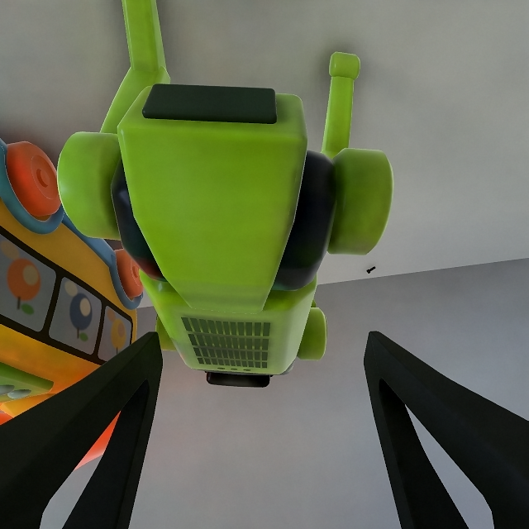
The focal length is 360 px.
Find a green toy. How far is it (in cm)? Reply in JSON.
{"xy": [214, 260], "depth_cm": 6.1}
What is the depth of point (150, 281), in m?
0.083
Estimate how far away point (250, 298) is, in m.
0.071
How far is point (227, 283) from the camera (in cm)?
6.5
